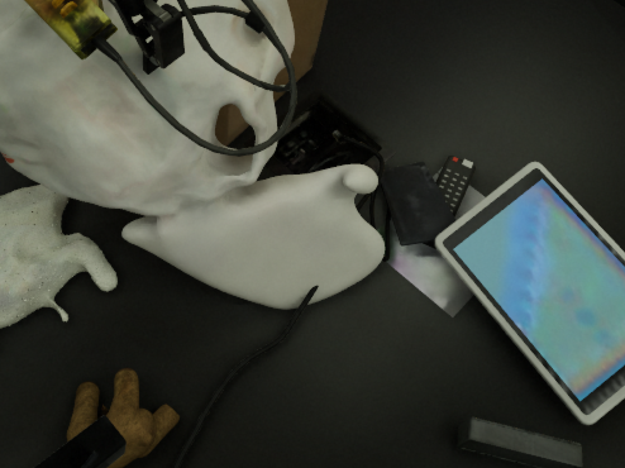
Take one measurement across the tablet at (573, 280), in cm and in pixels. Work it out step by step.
True size ≈ 18.0 cm
Endpoints: (508, 335), (617, 245)
Apparent size = √((617 - 508)² + (335 - 245)²) = 141 px
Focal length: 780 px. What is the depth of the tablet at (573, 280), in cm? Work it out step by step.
Depth = focal length × true size / apparent size = 780 × 18.0 / 141 = 99.6 cm
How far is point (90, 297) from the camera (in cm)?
98.9
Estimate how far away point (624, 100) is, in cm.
121.8
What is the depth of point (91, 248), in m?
0.975
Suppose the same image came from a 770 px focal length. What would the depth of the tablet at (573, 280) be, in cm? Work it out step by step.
Depth = focal length × true size / apparent size = 770 × 18.0 / 141 = 98.3 cm
